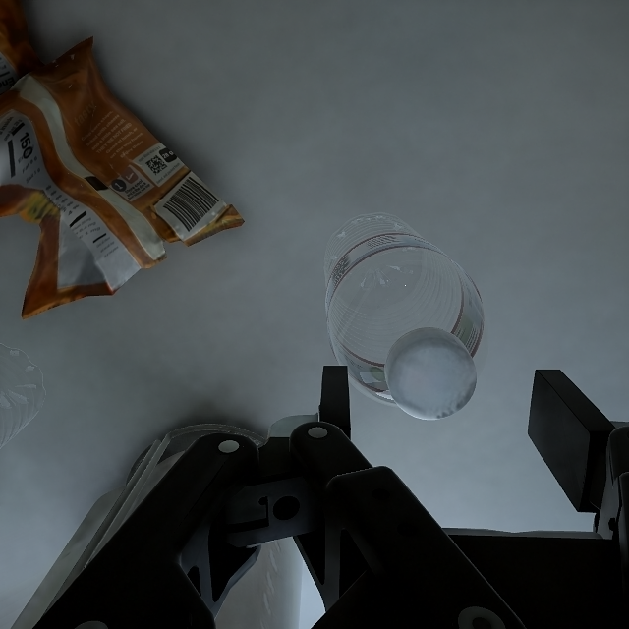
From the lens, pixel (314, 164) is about 0.35 m away.
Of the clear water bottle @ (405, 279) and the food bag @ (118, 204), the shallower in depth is the clear water bottle.
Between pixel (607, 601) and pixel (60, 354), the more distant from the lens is pixel (60, 354).
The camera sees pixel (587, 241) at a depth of 0.36 m.
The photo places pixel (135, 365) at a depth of 0.39 m.
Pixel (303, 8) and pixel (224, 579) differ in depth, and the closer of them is pixel (224, 579).
